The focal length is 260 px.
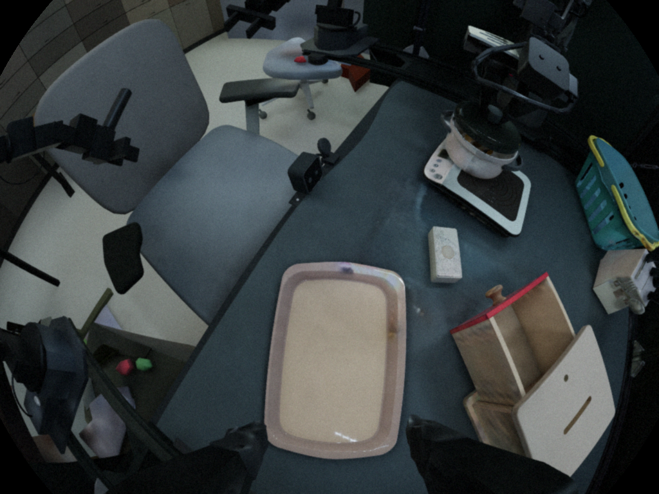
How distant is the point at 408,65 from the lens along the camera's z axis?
56.0 centimetres

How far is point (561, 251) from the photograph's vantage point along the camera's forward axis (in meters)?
0.328

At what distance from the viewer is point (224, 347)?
275 mm

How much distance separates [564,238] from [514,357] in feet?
0.900

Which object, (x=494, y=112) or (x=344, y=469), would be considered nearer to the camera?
(x=344, y=469)

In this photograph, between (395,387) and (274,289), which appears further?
(274,289)

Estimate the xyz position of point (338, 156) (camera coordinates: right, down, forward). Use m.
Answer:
(0.014, -0.145, 0.392)

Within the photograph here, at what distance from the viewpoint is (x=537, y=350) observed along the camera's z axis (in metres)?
0.240

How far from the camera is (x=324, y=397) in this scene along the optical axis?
25.1 centimetres

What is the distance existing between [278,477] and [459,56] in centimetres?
97.6

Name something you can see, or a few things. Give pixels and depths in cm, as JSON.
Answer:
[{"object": "rectangular tray", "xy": [362, 359], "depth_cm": 26.9}, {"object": "white pot", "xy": [461, 154], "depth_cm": 32.2}, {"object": "white block", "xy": [438, 251], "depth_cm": 30.5}, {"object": "wooden drawer cabinet", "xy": [529, 359], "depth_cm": 24.5}, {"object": "knife block", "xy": [615, 269], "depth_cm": 24.5}]

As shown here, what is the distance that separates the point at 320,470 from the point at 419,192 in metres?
0.401

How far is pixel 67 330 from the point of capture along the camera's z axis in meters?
0.240

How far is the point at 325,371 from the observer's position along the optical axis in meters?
0.264

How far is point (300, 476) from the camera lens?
209 millimetres

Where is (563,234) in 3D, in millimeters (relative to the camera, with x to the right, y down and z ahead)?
(446, -24, 343)

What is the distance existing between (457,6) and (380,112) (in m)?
0.429
